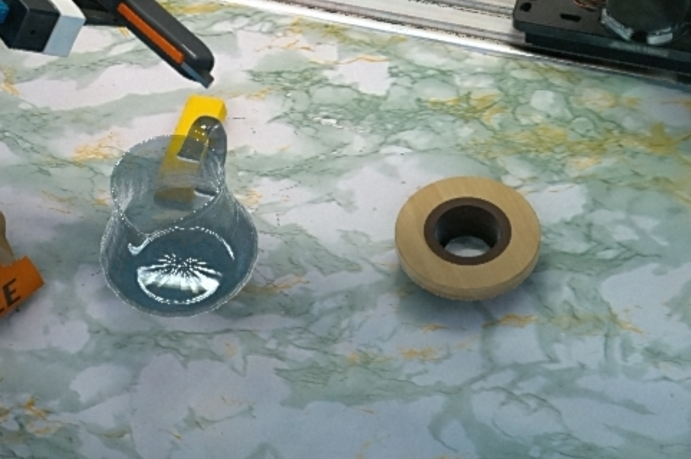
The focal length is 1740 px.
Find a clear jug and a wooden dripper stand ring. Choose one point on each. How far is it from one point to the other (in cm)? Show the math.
Clear jug: at (188, 208), depth ~ 124.9 cm
Wooden dripper stand ring: at (470, 278), depth ~ 116.7 cm
Difference across the image ~ 19.9 cm
Depth difference = 124.9 - 116.7 = 8.2 cm
Straight-line distance = sqrt(difference across the image**2 + depth difference**2) = sqrt(19.9**2 + 8.2**2) = 21.5 cm
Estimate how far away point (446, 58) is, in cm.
136.0
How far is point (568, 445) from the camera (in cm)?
110.3
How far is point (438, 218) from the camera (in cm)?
120.7
